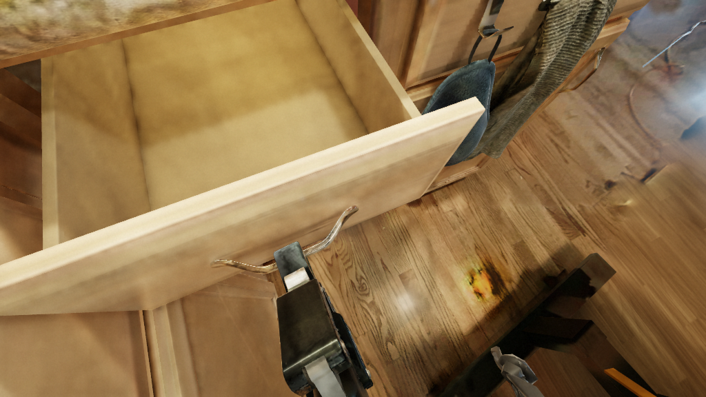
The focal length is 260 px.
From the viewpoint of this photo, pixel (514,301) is 0.946 metres away.
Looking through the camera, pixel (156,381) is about 0.253 metres away.
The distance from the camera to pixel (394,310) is 0.925 metres.
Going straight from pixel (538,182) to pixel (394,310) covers 0.835 metres.
